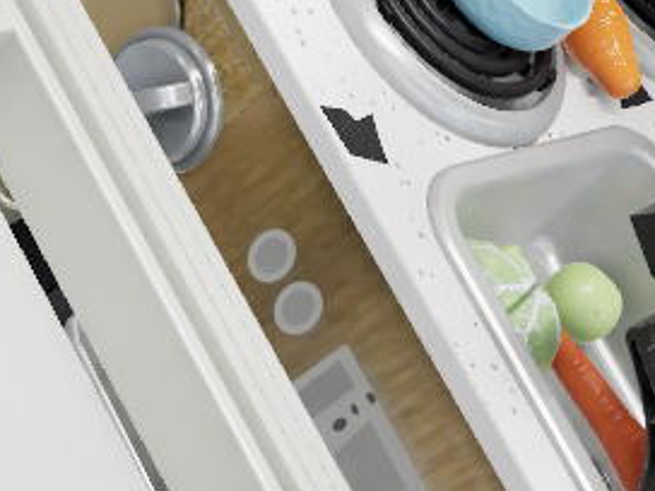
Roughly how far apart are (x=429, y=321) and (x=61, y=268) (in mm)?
158

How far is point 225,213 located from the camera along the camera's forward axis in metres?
1.009

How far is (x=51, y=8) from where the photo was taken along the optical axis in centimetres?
88.1

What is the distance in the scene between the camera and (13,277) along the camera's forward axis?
2.839ft

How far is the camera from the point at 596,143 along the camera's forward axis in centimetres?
108.3

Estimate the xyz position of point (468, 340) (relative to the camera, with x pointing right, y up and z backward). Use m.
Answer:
(0.054, -0.036, -0.955)

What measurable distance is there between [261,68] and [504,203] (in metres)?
0.133

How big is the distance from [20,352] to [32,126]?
0.262 feet

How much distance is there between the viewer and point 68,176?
85.7 centimetres

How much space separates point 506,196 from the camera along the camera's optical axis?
1045 mm

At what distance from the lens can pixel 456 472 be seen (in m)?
0.959

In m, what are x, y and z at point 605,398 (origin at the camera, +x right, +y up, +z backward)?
(0.118, -0.065, -1.060)

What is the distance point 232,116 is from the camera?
3.275 feet

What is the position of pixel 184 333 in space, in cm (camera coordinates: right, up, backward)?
(-4.8, -3.0, -83.9)

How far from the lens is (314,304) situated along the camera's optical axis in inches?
38.91
